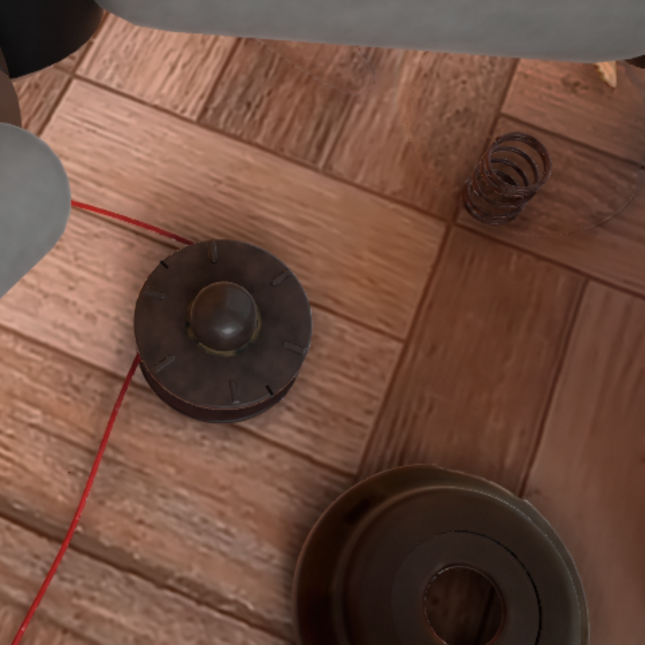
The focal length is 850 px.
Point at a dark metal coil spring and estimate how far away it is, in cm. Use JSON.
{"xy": [544, 153], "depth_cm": 28.2}
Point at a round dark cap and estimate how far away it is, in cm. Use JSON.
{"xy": [371, 582], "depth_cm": 23.3}
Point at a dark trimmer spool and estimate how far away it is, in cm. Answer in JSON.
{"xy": [238, 331], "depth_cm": 25.4}
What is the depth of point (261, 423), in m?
0.28
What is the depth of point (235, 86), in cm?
32.1
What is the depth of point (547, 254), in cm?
30.2
